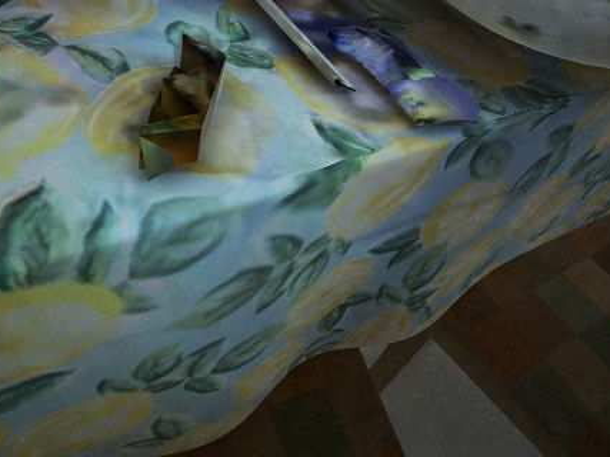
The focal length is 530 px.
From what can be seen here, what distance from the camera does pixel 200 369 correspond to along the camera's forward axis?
0.312 metres

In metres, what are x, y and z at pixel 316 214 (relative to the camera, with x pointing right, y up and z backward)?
(0.006, 0.007, -0.263)

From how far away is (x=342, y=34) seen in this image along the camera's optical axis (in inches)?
12.16

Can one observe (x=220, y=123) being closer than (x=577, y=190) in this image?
Yes

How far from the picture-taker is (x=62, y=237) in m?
0.188

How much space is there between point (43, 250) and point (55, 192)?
27mm

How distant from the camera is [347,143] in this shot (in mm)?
261

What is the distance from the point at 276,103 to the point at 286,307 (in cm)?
12.5

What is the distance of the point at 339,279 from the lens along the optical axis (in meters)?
0.355

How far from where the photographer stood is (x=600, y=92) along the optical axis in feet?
1.189

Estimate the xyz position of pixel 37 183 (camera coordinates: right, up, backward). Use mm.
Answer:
(-103, 17, -200)

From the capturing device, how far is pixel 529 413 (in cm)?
63.5

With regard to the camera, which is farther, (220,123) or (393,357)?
(393,357)

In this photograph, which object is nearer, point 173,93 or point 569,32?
point 173,93

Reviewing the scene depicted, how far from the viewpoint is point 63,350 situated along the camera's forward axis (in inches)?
9.13

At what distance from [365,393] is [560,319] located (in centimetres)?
28.4

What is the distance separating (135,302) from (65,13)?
158 millimetres
